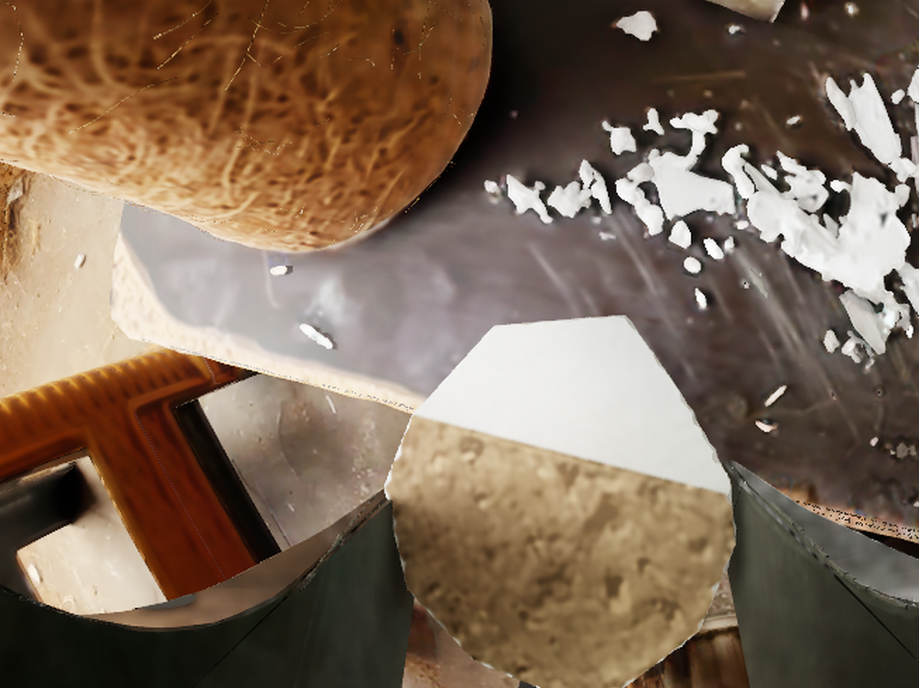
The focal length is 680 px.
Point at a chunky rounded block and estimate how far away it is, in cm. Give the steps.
Pixel: (552, 436)
Endpoints: (456, 367), (664, 658)
Size in pixels = √((664 - 456)² + (658 - 367)²) = 358 px
Real size ≈ 6.9 cm
Distance from the camera = focal length · real size / size in pixels = 680 · 6.9 / 358 = 13.1 cm
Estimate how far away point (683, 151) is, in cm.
18.5
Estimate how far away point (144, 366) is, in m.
0.511
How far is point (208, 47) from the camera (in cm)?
8.0
